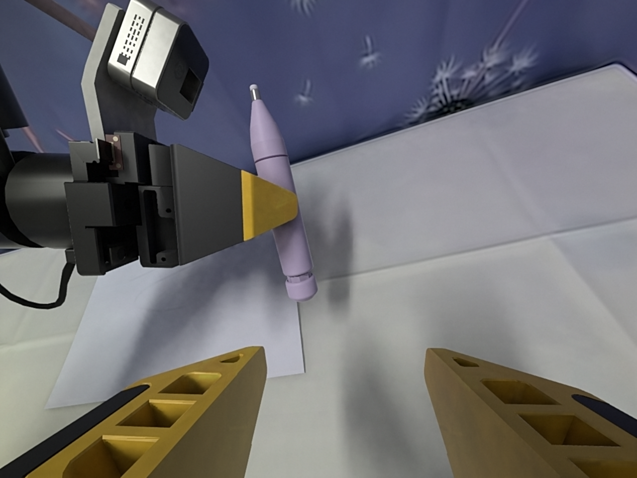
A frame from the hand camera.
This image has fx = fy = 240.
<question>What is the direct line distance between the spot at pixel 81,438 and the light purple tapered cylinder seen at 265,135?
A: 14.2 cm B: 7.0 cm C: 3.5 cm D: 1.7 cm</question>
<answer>A</answer>
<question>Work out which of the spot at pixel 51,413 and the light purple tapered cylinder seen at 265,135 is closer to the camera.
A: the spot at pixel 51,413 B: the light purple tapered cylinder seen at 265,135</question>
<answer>B</answer>
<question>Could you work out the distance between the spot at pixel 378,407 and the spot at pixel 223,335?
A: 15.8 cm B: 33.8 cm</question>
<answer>A</answer>
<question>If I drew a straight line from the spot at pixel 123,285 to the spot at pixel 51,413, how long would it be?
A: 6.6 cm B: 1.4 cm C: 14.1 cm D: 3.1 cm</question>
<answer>C</answer>
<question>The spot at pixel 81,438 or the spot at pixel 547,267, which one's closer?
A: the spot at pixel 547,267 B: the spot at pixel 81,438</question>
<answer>B</answer>
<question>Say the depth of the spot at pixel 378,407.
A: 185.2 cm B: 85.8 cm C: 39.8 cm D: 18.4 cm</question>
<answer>D</answer>
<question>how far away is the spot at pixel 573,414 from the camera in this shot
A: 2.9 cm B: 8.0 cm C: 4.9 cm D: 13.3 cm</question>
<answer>C</answer>
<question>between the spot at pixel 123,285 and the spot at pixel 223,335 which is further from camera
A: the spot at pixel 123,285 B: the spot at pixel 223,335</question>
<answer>A</answer>
